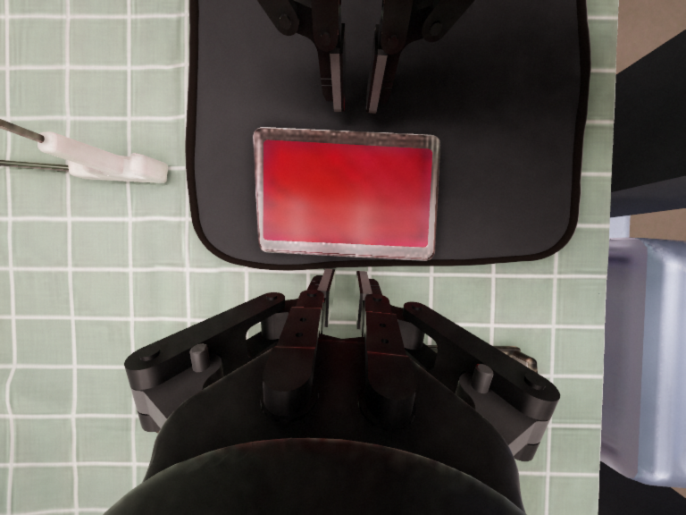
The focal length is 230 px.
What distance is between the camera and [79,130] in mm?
177

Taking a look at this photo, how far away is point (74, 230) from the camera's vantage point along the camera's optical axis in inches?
6.98

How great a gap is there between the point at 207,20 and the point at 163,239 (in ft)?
0.540

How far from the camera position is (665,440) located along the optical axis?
0.225 meters

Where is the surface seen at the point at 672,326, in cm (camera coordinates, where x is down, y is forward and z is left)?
(6.7, 22.2, -31.6)

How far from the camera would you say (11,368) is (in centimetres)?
18.1

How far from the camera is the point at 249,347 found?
0.105 m

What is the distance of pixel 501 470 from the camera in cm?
4.8

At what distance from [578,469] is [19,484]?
43.4 cm

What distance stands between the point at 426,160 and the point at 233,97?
0.147m

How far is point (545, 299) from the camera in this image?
17.6 cm

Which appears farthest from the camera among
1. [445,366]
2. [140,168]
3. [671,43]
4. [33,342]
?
[671,43]

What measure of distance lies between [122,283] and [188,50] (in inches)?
7.26

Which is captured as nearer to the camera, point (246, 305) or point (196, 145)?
point (246, 305)

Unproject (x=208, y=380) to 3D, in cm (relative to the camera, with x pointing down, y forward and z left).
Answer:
(3.9, 7.3, 4.3)

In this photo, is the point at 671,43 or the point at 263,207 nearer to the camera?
the point at 263,207

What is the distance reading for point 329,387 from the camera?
0.064m
